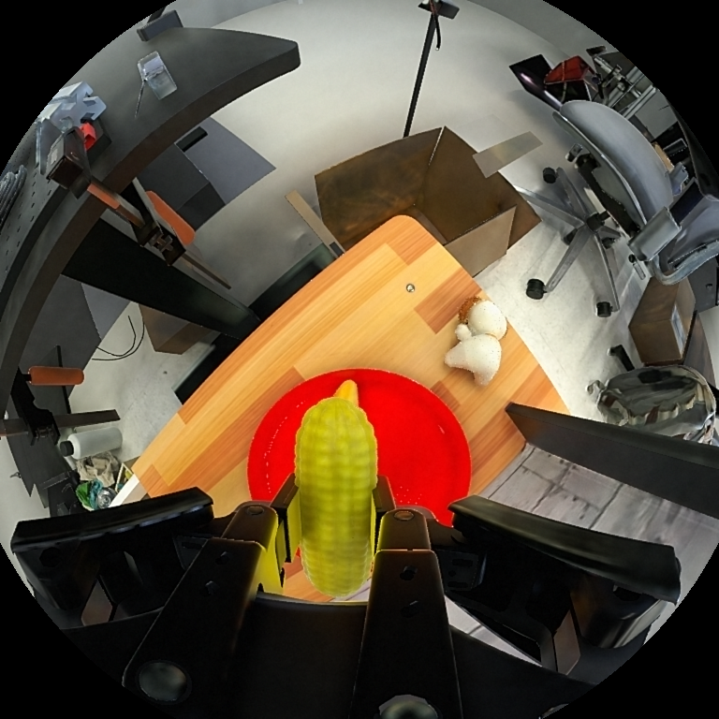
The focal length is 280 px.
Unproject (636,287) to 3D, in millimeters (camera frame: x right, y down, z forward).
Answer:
(1382, -358, 862)

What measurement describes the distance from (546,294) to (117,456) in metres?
1.736

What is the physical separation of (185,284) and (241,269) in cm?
47.0

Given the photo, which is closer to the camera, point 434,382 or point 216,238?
point 434,382

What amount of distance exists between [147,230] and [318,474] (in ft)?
0.654

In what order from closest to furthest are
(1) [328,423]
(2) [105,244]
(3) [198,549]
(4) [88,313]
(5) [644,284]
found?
(3) [198,549]
(1) [328,423]
(2) [105,244]
(4) [88,313]
(5) [644,284]

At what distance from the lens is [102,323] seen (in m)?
0.771

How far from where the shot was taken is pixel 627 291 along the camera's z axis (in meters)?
0.856

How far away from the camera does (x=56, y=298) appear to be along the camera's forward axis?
2.511ft

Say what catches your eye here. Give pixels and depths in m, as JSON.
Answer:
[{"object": "white garlic", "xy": [483, 356], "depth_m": 0.190}, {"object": "yellow corn", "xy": [327, 450], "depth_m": 0.084}]

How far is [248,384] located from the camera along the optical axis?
224 mm

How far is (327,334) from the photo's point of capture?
22.8 centimetres

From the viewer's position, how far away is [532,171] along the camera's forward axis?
871mm

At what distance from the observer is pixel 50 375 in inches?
7.64

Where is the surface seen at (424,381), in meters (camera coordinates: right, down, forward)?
(0.054, 0.018, 0.227)

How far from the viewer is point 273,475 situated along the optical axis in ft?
0.712

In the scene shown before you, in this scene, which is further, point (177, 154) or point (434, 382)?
point (177, 154)

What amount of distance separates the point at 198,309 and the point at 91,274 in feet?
0.839
